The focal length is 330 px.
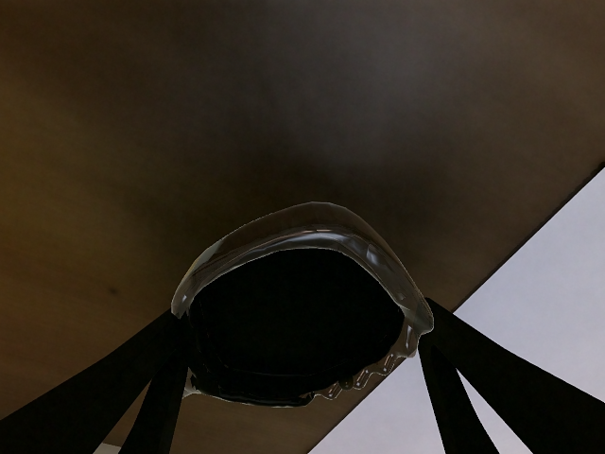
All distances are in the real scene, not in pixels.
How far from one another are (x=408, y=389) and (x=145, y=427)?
146mm

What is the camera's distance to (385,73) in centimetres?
10.6

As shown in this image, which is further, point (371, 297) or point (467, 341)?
point (371, 297)

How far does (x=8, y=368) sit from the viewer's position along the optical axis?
17.6 cm

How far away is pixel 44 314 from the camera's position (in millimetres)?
157

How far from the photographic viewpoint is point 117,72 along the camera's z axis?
105 mm

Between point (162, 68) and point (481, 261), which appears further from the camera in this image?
point (481, 261)

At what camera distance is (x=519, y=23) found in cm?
10.0

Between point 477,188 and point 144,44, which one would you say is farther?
point 477,188

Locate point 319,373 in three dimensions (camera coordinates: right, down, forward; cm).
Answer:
(0.6, 5.2, 11.8)

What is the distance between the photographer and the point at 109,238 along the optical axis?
0.447 feet

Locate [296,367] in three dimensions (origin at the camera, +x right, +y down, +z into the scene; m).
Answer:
(-0.002, 0.050, 0.118)

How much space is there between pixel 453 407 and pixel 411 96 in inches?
3.73

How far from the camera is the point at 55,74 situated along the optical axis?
10.5cm

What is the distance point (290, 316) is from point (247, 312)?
14 millimetres

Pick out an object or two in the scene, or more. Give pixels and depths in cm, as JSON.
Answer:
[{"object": "dish", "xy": [267, 340], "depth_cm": 11.1}]

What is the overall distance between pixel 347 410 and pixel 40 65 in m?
0.217

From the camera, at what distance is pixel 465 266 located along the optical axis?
0.480 feet
